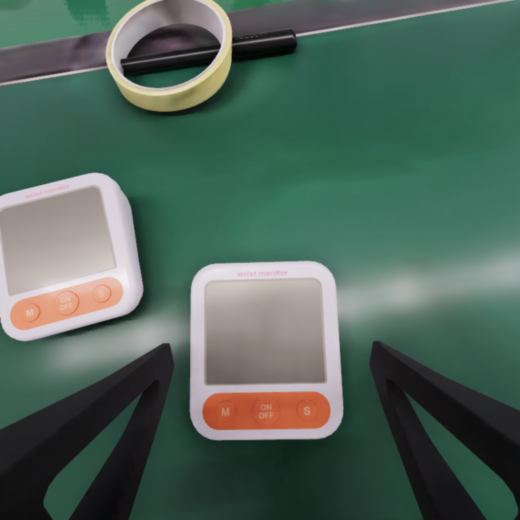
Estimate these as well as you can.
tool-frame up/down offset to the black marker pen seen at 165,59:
Up: 0.150 m.
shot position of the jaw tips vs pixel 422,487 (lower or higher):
Higher.
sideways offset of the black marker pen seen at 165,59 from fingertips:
Left: 0.079 m.
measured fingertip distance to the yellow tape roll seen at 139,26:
0.251 m.
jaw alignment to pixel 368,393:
Right: 0.053 m and down: 0.035 m.
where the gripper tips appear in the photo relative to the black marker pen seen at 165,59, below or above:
Below.
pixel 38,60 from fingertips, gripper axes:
Left: 0.188 m, up: 0.155 m and forward: 0.154 m.
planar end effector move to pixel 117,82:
Left: 0.106 m and up: 0.130 m.
